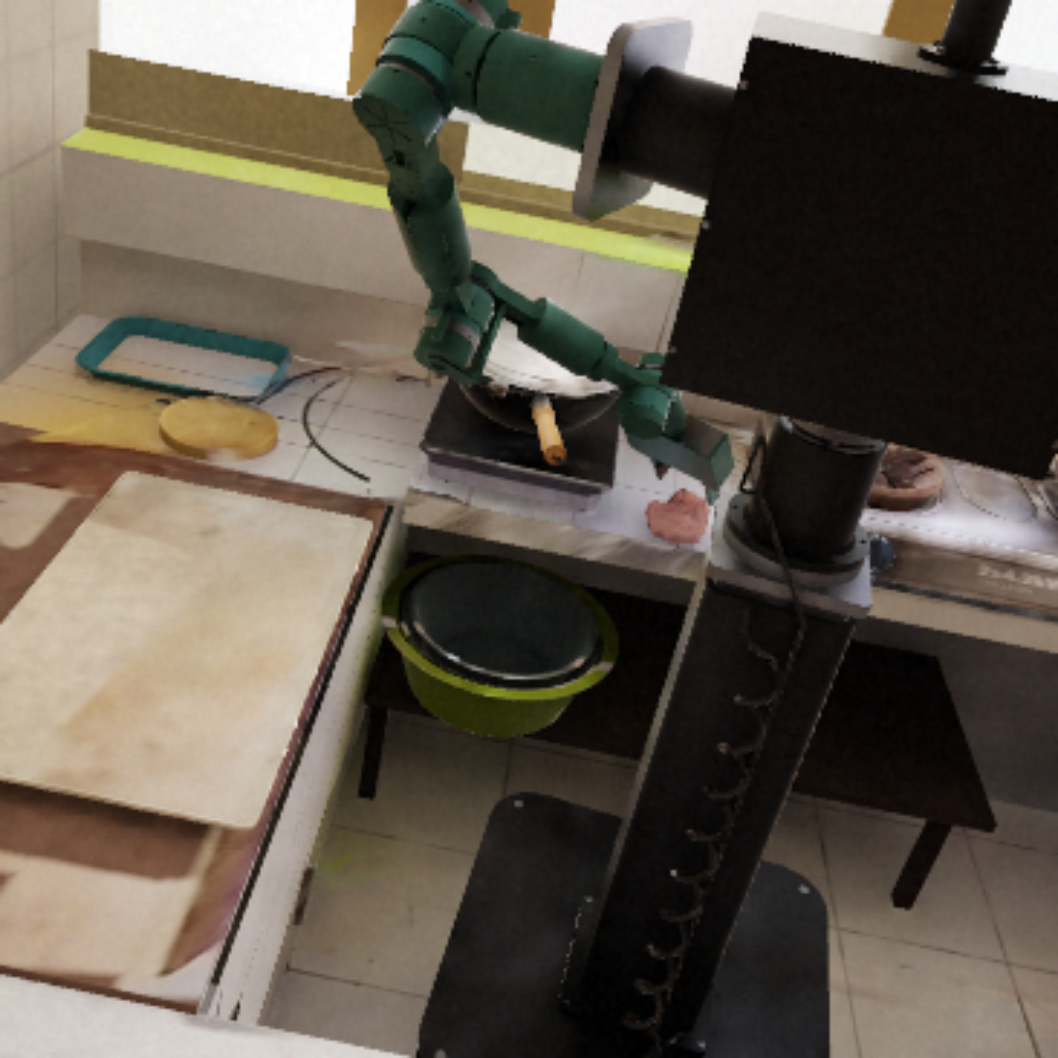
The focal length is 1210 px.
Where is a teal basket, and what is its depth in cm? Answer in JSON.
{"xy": [145, 328], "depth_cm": 210.6}
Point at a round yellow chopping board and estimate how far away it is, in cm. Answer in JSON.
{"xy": [221, 437], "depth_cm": 180.2}
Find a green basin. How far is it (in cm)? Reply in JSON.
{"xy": [536, 715], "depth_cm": 185.8}
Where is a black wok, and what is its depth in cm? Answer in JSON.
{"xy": [559, 411], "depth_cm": 173.5}
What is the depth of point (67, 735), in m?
1.196
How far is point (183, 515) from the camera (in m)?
1.567
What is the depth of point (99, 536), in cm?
149.7
